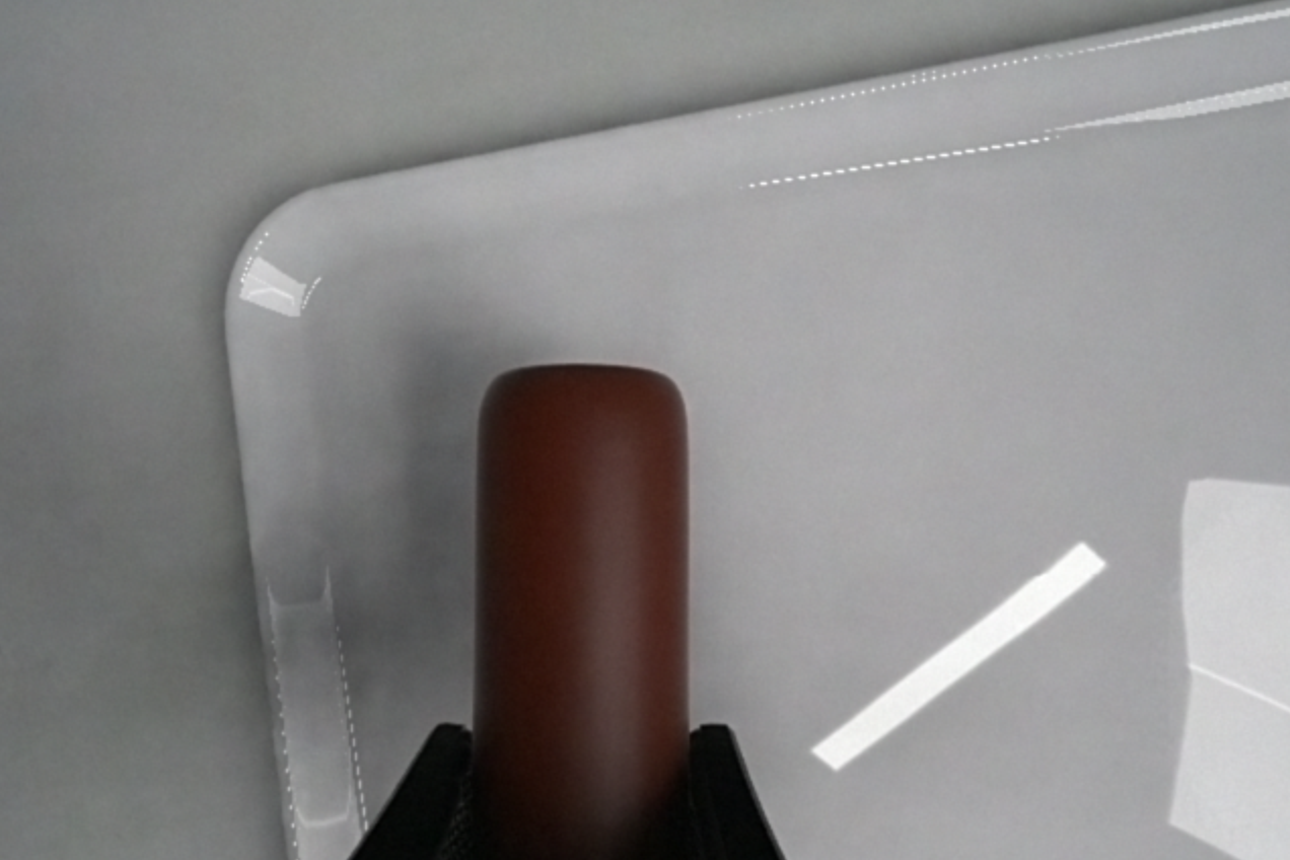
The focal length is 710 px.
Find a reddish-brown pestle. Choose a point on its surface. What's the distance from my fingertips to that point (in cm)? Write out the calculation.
Where the fingertips would meet: pixel (584, 769), depth ≈ 10.7 cm
Reddish-brown pestle: pixel (593, 601), depth ≈ 8.9 cm
Ahead = object depth - fingertip depth = 8.9 - 10.7 = -1.8 cm
Right of the fingertips ≈ 0.3 cm
Down from the fingertips ≈ -2.9 cm
Distance = √(ahead² + right² + down²) = √((-1.8)² + 0.3² + (-2.9)²) = 3.4 cm
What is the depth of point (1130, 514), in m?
0.131
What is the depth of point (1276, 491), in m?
0.127
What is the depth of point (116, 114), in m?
0.169
